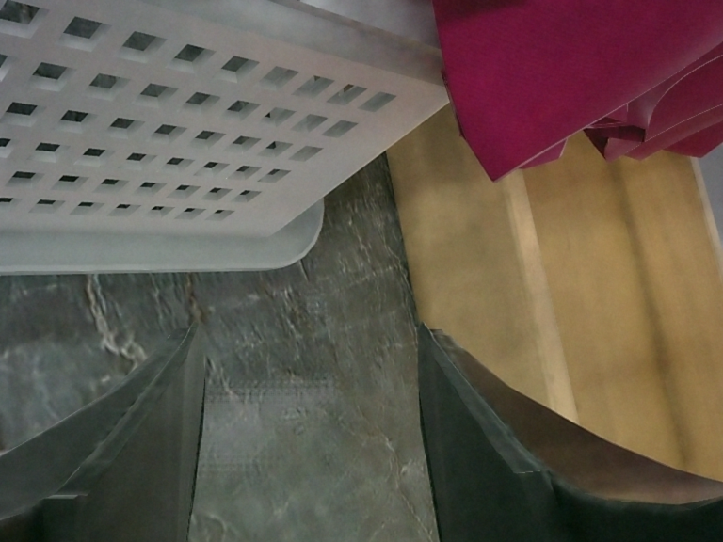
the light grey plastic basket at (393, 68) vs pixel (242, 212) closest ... light grey plastic basket at (393, 68)
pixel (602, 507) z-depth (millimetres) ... 62
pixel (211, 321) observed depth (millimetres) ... 232
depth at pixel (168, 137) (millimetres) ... 168
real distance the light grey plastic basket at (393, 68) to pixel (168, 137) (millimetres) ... 55
